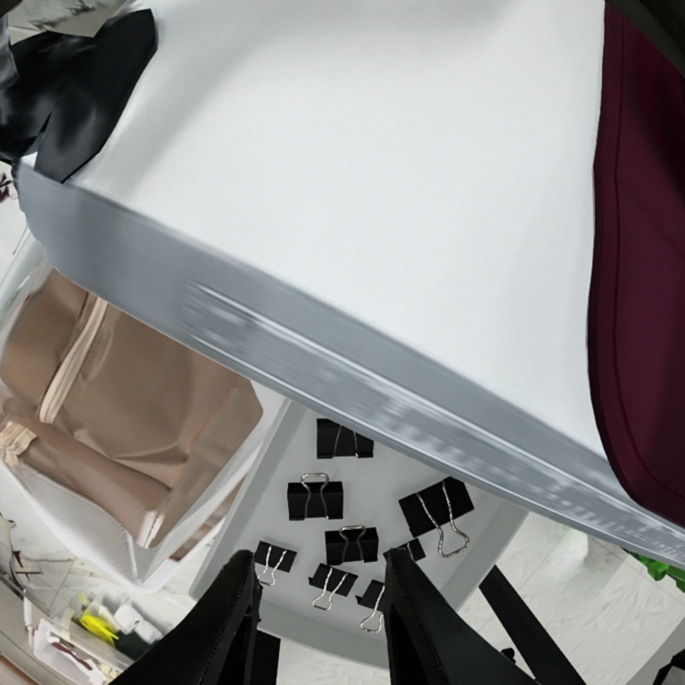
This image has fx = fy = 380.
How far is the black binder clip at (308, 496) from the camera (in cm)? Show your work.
Actual span: about 2.5 cm
Edges: (287, 497), (343, 495)
Span in pixels = sqrt((343 - 287)^2 + (497 - 495)^2) = 56 px
Depth = focal length * actual span / span in pixels = 380 * 2.5 / 56 = 17.0 cm
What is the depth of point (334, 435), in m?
0.160
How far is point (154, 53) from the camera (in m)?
0.101
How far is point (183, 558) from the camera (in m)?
0.248
